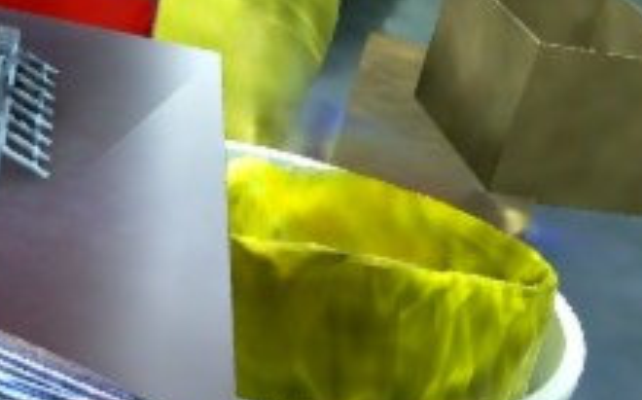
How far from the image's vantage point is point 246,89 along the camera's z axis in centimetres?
253.1

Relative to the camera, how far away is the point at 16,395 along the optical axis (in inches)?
23.97

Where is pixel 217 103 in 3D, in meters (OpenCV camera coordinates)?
(-0.066, -0.061, 0.970)

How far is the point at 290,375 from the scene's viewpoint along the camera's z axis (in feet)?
4.162

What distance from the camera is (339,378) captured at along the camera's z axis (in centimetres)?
124.6

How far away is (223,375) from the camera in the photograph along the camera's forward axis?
676mm

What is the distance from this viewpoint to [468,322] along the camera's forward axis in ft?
4.000

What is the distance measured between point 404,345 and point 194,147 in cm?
36.8

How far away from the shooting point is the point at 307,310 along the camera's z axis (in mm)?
1216

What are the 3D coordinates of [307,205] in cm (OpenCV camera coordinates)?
(-1.4, 0.6, 155.9)

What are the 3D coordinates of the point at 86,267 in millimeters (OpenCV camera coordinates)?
(-114, 32, 733)

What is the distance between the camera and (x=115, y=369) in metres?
0.657

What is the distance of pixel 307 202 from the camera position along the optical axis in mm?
1561

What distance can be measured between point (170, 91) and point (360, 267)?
276 mm
